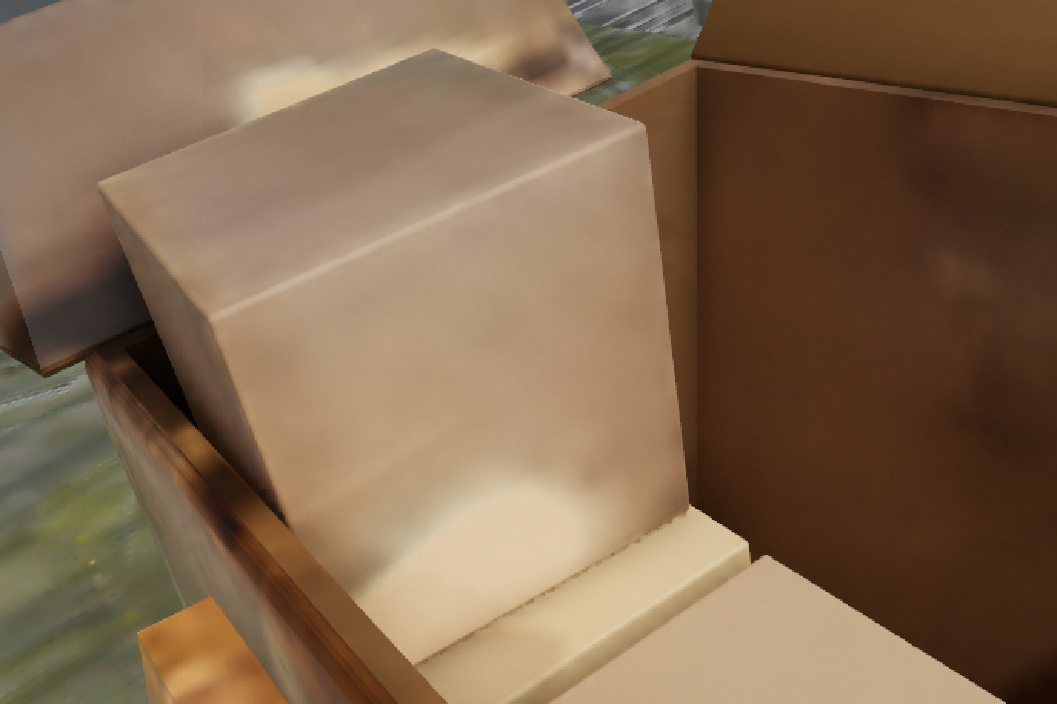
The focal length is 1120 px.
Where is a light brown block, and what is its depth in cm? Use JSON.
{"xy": [510, 428], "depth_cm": 14.1}
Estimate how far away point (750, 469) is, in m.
0.24
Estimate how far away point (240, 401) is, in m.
0.12
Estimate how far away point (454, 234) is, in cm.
12.5
